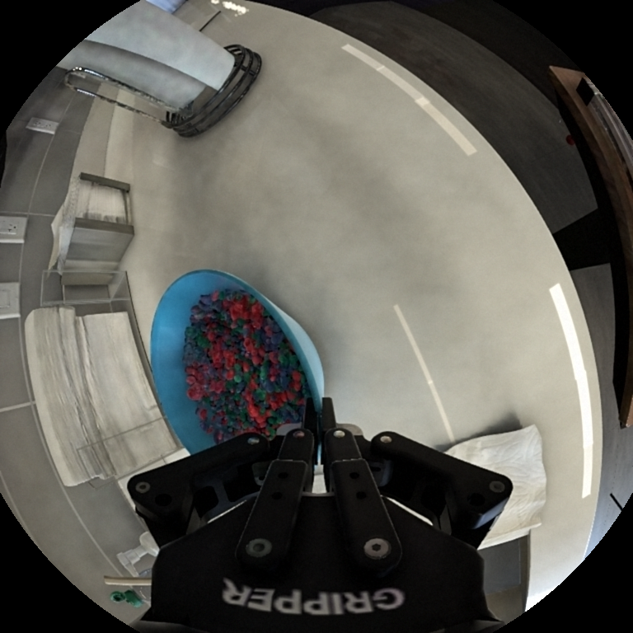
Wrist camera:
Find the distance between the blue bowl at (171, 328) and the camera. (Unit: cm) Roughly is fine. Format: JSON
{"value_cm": 20}

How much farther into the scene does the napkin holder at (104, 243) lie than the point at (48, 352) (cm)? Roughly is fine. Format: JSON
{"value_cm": 10}

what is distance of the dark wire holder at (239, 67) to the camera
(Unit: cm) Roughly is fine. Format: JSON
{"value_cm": 18}

